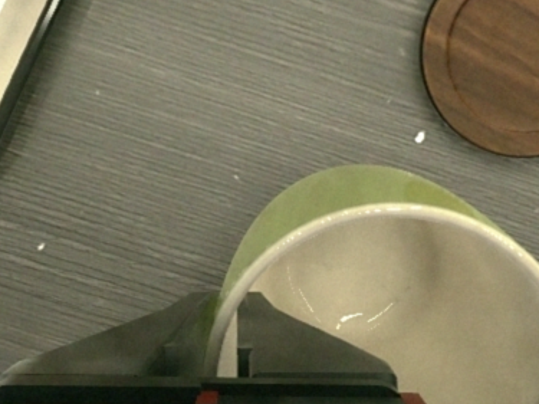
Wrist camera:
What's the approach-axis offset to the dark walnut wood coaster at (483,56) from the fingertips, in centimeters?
approx. 11.4 centimeters

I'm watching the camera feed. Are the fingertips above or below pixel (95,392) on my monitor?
above

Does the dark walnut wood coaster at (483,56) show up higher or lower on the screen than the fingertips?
higher

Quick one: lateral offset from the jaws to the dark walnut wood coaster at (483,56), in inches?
3.9 inches right

